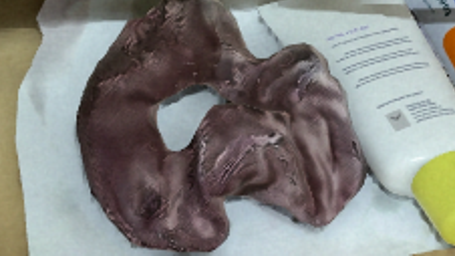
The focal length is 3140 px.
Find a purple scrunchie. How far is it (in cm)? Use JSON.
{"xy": [170, 202], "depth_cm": 107.6}
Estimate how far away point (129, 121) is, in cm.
108.7
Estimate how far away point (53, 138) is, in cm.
110.2
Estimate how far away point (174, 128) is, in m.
1.12
